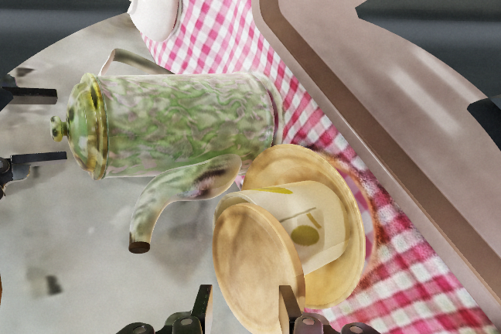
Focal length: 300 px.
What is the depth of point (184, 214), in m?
0.359
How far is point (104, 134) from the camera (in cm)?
23.8
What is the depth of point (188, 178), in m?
0.275
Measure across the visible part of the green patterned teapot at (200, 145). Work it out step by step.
Actual size ≈ 16.5 cm
Endpoints: (107, 152), (272, 140)
Apparent size = √((272 − 107)² + (152 − 140)²) = 165 px
